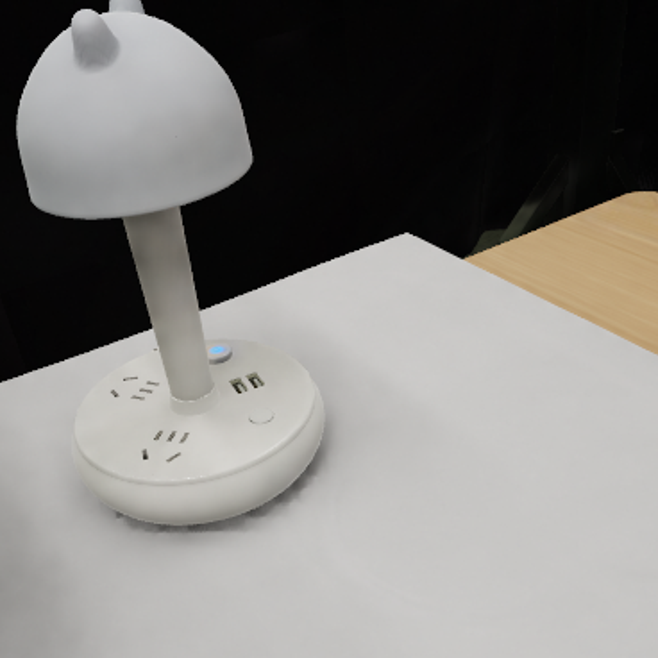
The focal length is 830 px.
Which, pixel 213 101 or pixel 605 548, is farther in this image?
pixel 605 548

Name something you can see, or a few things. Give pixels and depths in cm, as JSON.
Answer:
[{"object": "white desk lamp", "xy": [194, 404], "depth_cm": 37.6}]

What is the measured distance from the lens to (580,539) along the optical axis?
0.33 meters

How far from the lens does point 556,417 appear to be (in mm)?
402

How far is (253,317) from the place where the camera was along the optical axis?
51.4 centimetres

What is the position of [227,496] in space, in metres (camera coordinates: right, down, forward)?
(-0.043, 0.071, 0.344)

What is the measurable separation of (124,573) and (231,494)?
54 mm

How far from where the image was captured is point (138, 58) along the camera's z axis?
28.7 cm

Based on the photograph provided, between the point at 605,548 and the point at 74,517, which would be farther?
the point at 74,517

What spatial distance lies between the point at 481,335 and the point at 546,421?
3.34 inches

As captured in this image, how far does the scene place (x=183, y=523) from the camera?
0.35m

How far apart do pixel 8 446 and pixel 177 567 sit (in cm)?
13.7

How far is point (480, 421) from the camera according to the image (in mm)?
405

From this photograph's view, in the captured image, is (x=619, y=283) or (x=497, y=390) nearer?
(x=497, y=390)

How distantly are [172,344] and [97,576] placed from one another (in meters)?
0.10

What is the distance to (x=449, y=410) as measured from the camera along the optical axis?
16.31 inches

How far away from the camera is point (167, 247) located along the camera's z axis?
337mm

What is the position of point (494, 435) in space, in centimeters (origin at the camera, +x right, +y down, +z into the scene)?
(7.8, 5.1, 39.4)
